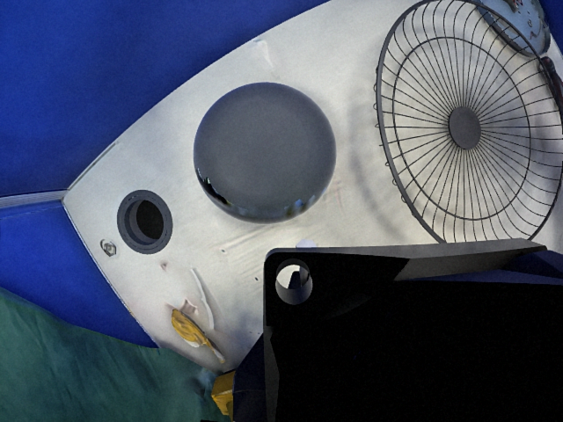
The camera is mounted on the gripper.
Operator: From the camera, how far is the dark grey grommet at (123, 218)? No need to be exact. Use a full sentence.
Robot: Seen from the camera, the dark grey grommet at (123, 218) lies at a depth of 29 cm.
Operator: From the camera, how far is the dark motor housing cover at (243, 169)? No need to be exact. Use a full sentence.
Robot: Seen from the camera, the dark motor housing cover at (243, 169) lies at a depth of 16 cm.
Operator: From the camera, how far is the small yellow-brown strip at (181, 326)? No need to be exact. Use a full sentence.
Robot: Seen from the camera, the small yellow-brown strip at (181, 326) lies at a depth of 29 cm.
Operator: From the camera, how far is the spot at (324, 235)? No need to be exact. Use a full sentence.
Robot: Seen from the camera, the spot at (324, 235) lies at a depth of 29 cm.
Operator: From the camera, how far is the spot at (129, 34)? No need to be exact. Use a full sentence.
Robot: Seen from the camera, the spot at (129, 34) lies at a depth of 14 cm.
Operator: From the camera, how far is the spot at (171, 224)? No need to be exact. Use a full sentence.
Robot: Seen from the camera, the spot at (171, 224) lies at a depth of 29 cm.
